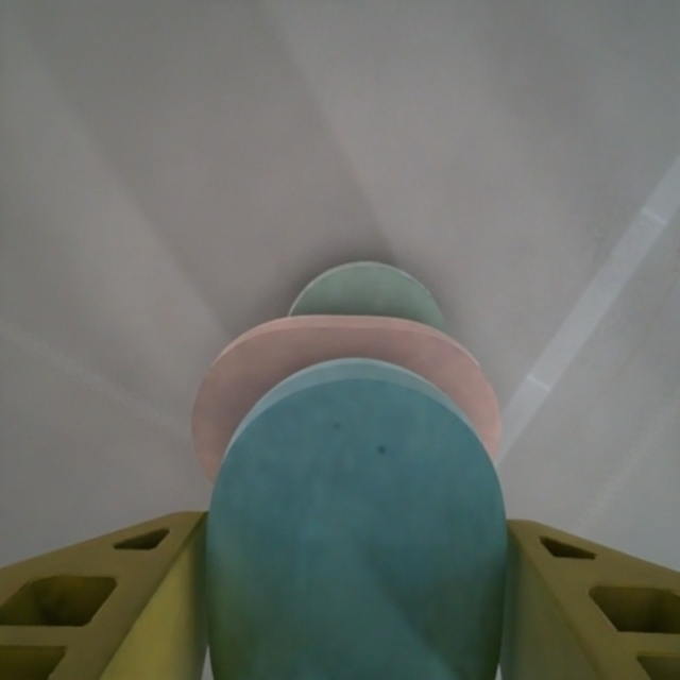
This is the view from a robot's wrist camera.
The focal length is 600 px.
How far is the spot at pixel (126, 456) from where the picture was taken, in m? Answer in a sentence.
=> The spot at pixel (126, 456) is at a depth of 0.174m.
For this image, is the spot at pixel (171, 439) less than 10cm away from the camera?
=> nope
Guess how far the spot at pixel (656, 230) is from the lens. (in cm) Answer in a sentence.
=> The depth of the spot at pixel (656, 230) is 15.8cm.
